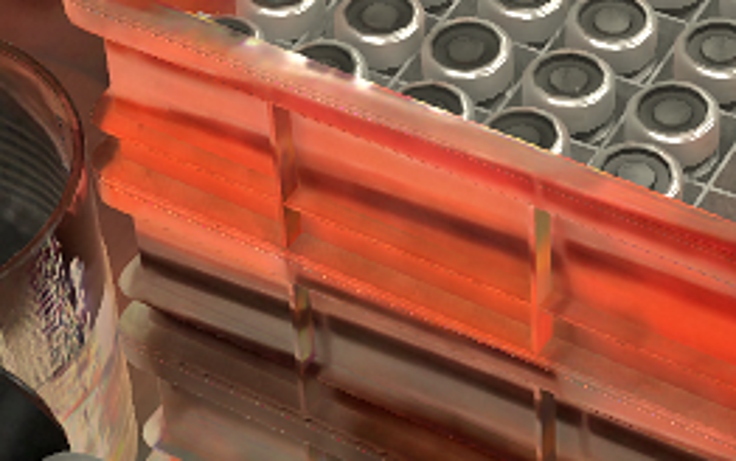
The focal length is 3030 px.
Query: Find the distance between the point at (580,431) and the camera.
Result: The photo places the point at (580,431) at a depth of 1151 mm.
Query: Please give distance of the point at (335,223) from the point at (639,338).
Result: The estimated distance from the point at (639,338) to the point at (335,223) is 127 mm.
Query: distance from camera to the point at (335,223)?
Result: Looking through the camera, the point at (335,223) is about 1134 mm away.
Query: Is the camera more than 3000 mm away from the point at (206,26)?
Result: nope
Query: how far is the point at (498,71) from the point at (346,321) in real life
Result: The Euclidean distance from the point at (346,321) to the point at (498,71) measures 120 mm.
